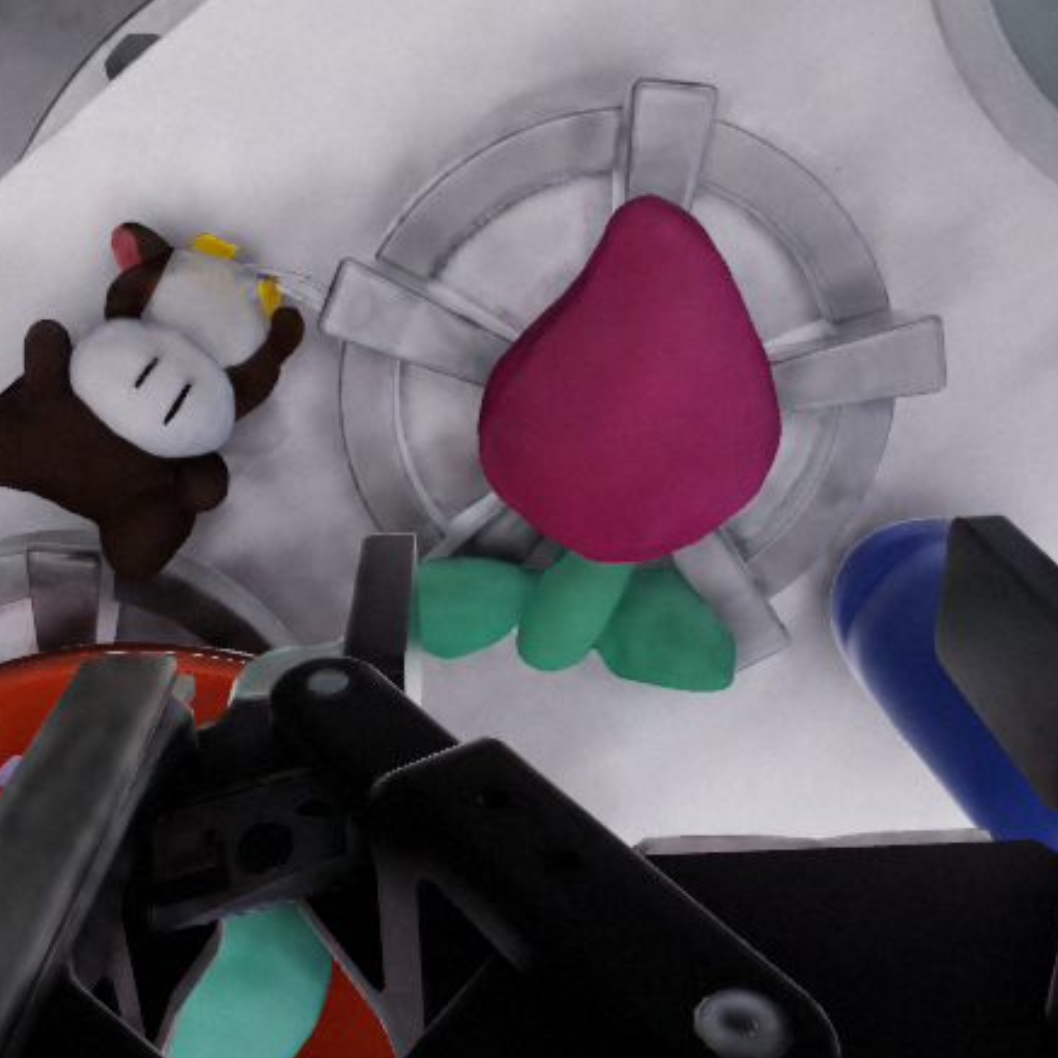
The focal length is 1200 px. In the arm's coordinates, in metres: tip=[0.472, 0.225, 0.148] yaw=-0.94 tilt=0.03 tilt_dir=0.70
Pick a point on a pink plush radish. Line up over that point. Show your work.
Pink plush radish: pixel (594, 466)
Going straight down, the gripper lands at: (618, 433)
Offset right in the image ≈ -0.005 m
Offset up in the image ≈ -0.006 m
Image right, in the arm's axes = (cos(yaw), sin(yaw)) = (cos(-0.94), sin(-0.94)) = (0.590, -0.808)
Image up, in the arm's axes = (-sin(yaw), cos(yaw)) = (0.808, 0.590)
Move = offset right × image right + offset up × image up = -0.005 × (0.590, -0.808) + (-0.006) × (0.808, 0.590) = (-0.008, 0.001) m
Goal = tip + move = (0.472, 0.225) + (-0.008, 0.001) = (0.464, 0.226) m
Length of the move = √((-0.008)² + 0.001²) = 0.008 m
Lined up before moving (within 0.02 m)? 0.008 < 0.02, so yes
